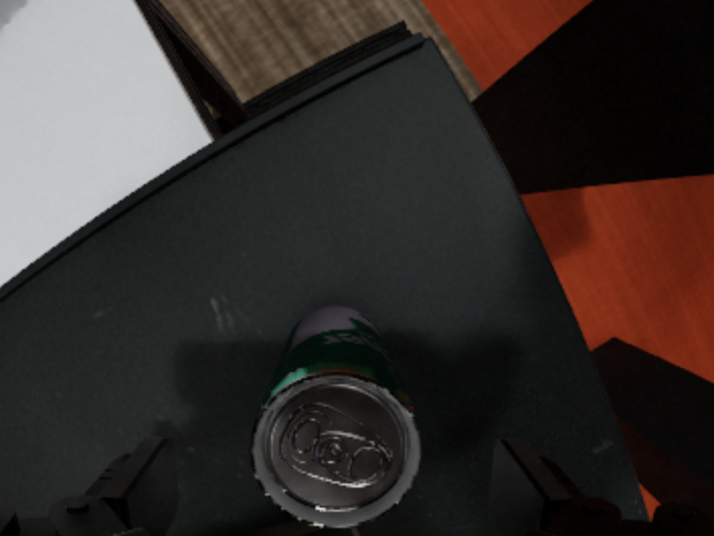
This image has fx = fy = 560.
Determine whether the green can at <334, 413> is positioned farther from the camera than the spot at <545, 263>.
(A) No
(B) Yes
A
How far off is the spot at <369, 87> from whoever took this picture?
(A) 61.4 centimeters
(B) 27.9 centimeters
B
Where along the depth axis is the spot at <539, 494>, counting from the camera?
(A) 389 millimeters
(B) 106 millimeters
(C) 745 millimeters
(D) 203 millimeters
B
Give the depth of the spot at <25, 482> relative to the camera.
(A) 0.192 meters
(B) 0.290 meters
B
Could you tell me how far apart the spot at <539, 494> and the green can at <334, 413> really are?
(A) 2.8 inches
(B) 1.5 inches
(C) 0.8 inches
A
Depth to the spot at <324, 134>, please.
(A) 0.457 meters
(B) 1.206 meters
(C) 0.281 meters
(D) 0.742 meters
C
